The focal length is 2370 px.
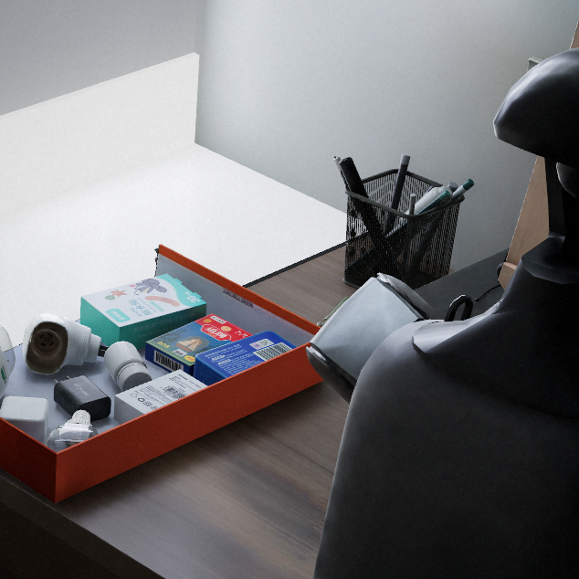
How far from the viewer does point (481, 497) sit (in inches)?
53.90

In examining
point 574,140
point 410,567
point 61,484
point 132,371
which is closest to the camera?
point 574,140

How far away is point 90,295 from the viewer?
2.135 metres

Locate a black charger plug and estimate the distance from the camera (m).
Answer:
[73,394], 1.995 m

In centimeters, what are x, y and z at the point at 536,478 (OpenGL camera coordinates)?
(14.0, -10.8, -134.6)

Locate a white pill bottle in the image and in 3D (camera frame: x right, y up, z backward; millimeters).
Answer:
[126, 350], at (-141, -52, -2047)

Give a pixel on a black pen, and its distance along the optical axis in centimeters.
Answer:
[346,170], 220.7 centimeters

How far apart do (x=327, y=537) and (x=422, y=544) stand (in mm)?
81

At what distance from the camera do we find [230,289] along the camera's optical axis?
214.4 cm

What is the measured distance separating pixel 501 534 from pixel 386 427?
0.337 feet

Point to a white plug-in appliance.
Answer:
(45, 351)

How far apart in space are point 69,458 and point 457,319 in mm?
380

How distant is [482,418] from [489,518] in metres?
0.058

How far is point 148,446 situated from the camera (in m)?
1.945

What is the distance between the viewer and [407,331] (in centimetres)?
144.4

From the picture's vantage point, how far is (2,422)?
6.250 ft

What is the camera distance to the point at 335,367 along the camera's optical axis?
4.905 ft

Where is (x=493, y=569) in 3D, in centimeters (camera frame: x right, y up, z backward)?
(11.8, -16.1, -136.6)

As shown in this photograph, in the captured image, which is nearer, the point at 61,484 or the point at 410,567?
the point at 410,567

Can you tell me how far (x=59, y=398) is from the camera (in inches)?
78.97

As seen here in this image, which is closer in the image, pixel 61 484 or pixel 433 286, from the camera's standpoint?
pixel 61 484
